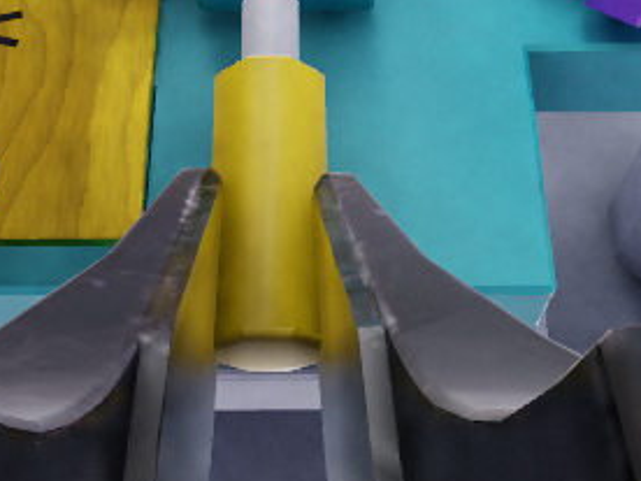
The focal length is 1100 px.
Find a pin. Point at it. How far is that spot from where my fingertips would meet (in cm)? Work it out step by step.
Where the fingertips would meet: pixel (268, 162), depth ~ 14.3 cm
Pin: pixel (275, 189), depth ~ 13.7 cm
Forward = object depth - fingertip depth = 13.7 - 14.3 = -0.6 cm
Right of the fingertips ~ 0.1 cm
Down from the fingertips ~ 0.3 cm
Total distance = sqrt(forward**2 + right**2 + down**2) = sqrt((-0.6)**2 + 0.1**2 + 0.3**2) = 0.7 cm
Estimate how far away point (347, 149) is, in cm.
17.8
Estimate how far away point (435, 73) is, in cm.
18.5
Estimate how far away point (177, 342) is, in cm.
9.2
